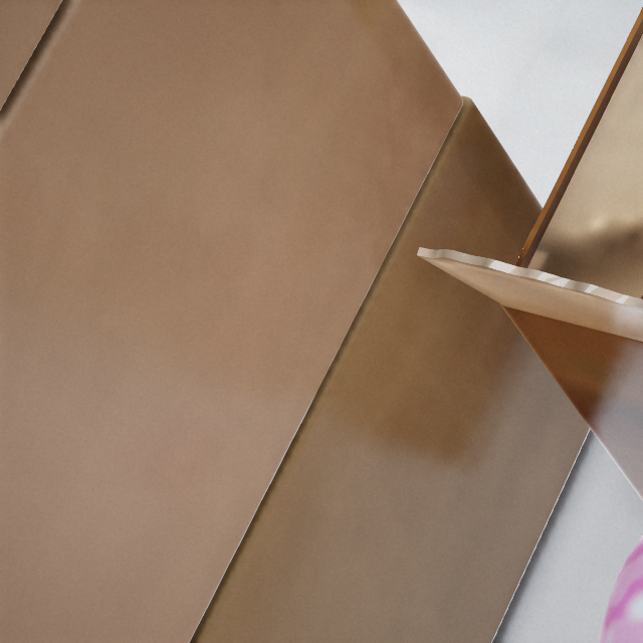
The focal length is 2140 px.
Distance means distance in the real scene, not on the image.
**Question:** How far is point (138, 600) away from point (1, 182)? Tell me briefly.
**Answer:** Roughly 11.7 cm in a straight line.

**Question:** Is point (87, 295) less than 90 cm away from where the picture was taken?
**Answer:** Yes.

**Question:** how far is point (87, 295) from point (393, 537) in real life
Tell me briefly.
**Answer:** approx 15.7 cm

**Question:** What's the distance from my viewpoint to point (138, 600)? Answer in a sentence.
**Answer:** It's 50.0 cm away.

**Question:** What's the distance to point (75, 410) from the camera position? Tell me briefly.
**Answer:** 46.7 cm or so.

**Question:** What is the Euclidean distance between point (75, 410) and point (17, 241)? Tell me briefly.
**Answer:** Estimated: 4.6 cm.

